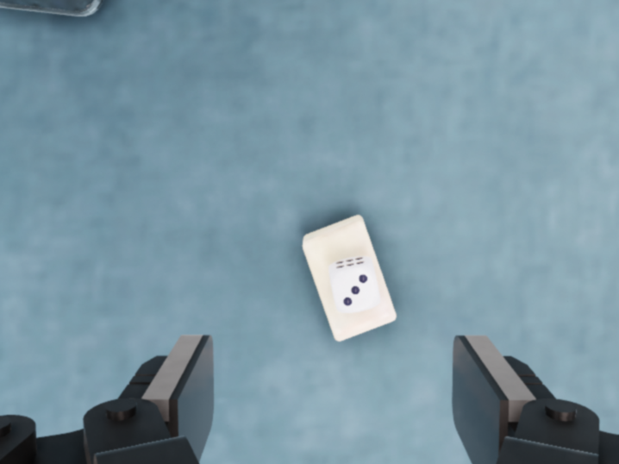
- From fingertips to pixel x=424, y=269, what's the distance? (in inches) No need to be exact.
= 5
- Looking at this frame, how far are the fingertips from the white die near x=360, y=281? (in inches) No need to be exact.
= 4
